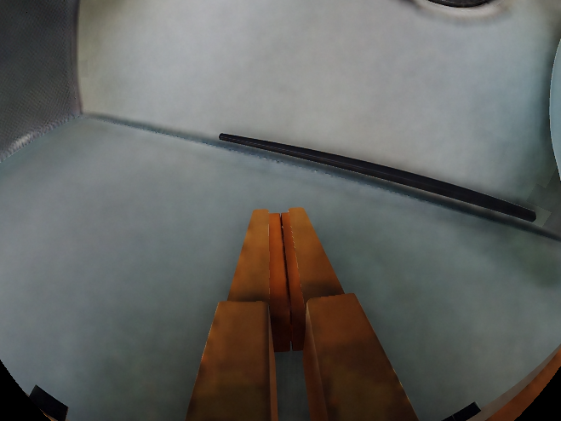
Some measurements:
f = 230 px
Q1. Forward distance along the gripper's pointing direction, fingertips to the black chopstick near (395,175)?
[1] 0.05 m
[2] 0.03 m
A1. [1]

Q2. which way to nudge the arm for the black chopstick near (395,175), left or right
[1] right
[2] left
A2. [1]

Q3. If the gripper were to line up with point (65,89), would it shift left or right?
[1] right
[2] left
A3. [2]

Q4. How far forward is point (65,89), measured from the fingertips along where the gripper points?
[1] 0.07 m
[2] 0.11 m
[3] 0.25 m
[4] 0.17 m
A4. [2]

